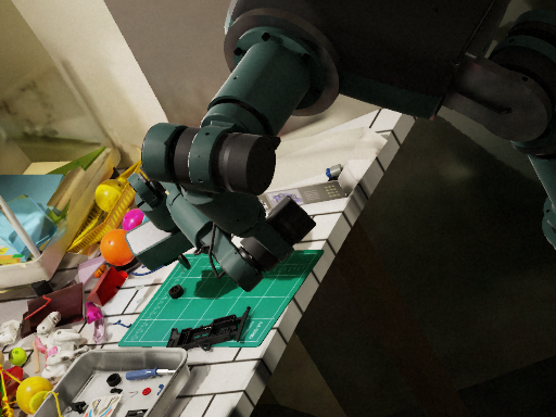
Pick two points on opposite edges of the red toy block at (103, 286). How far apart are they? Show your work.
Real span ≈ 3.6 cm
Endpoints: (97, 282), (115, 294)
Span in pixels = sqrt((115 - 97)^2 + (294 - 282)^2) = 22 px
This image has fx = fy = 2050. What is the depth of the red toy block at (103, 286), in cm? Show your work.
Depth = focal length * real span / span in pixels = 2050 * 3.6 / 22 = 335.5 cm
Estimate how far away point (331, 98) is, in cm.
267.0
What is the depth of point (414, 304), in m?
3.75
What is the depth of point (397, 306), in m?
3.56
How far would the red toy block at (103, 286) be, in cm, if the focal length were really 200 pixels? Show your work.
Depth = focal length * real span / span in pixels = 200 * 3.6 / 22 = 32.7 cm
